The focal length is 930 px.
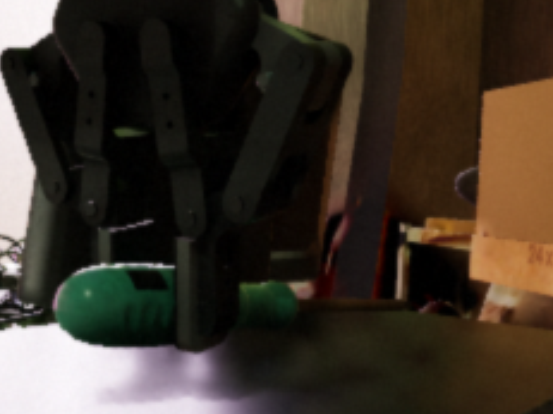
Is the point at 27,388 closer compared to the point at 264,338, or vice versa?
the point at 27,388

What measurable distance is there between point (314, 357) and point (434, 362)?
0.058 m

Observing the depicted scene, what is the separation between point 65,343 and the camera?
415mm

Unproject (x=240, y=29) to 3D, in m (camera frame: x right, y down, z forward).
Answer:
(-0.011, -0.053, 0.276)

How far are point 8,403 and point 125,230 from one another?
6.7cm

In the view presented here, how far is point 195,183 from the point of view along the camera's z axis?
11.44 inches

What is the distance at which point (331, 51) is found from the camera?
0.272m

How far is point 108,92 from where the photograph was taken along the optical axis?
0.984ft

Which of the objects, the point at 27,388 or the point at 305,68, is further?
the point at 27,388

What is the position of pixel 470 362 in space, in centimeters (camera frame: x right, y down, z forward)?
(9.2, 7.3, 45.7)

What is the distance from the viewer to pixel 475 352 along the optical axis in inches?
19.28

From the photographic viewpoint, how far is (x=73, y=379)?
1.115ft

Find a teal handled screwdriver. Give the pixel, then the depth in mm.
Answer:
(120, 288), 284 mm

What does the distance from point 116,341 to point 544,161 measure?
53.23 inches

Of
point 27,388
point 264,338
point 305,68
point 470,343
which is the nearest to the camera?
point 305,68

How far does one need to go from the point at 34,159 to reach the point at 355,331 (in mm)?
261

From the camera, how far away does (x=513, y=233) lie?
1630mm

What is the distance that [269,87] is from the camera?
272 millimetres
